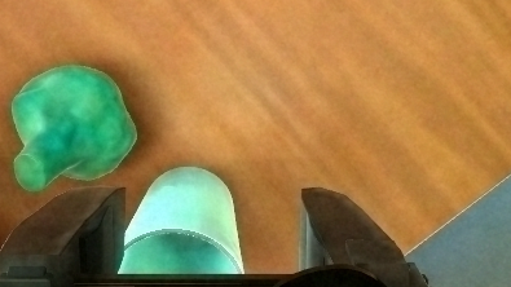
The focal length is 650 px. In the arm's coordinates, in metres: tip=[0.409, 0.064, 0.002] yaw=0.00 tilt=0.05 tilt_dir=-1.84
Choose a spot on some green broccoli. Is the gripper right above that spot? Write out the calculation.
Green broccoli: pixel (65, 101)
Going straight down, the gripper lands at: (220, 116)
Offset right in the image ≈ -0.059 m
Offset up in the image ≈ 0.015 m
Image right, in the arm's axes = (cos(yaw), sin(yaw)) = (cos(0.00), sin(0.00)) = (1.000, 0.000)
Image up, in the arm's axes = (-sin(yaw), cos(yaw)) = (0.000, 1.000)
Move = offset right · image right + offset up · image up = -0.059 · (1.000, 0.000) + 0.015 · (0.000, 1.000) = (-0.059, 0.015) m
New position = tip + move = (0.409, 0.064) + (-0.059, 0.015) = (0.350, 0.079) m
Distance to move = √((-0.059)² + 0.015²) = 0.061 m
Lined up (within 0.02 m)? 0.061 ≥ 0.02, so no
